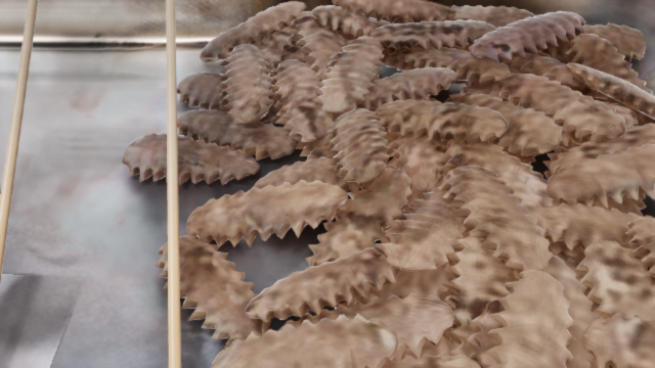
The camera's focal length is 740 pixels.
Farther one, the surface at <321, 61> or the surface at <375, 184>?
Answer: the surface at <321, 61>
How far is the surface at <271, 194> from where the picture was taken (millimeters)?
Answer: about 209 millimetres
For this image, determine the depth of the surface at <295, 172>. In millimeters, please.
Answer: about 219 millimetres
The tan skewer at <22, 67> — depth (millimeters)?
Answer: about 228 millimetres
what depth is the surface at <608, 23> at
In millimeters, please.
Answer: about 269 millimetres
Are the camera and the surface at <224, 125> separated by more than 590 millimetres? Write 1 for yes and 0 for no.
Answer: 0
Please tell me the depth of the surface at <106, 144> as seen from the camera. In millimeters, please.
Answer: about 244 millimetres
